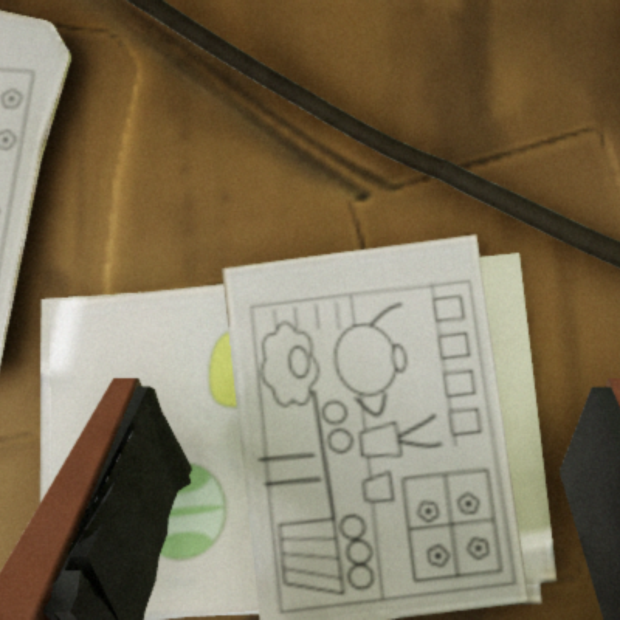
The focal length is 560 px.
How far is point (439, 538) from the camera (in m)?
0.119
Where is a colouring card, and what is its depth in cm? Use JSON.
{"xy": [326, 485], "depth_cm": 12.0}
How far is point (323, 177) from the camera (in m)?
0.129
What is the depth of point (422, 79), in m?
0.131
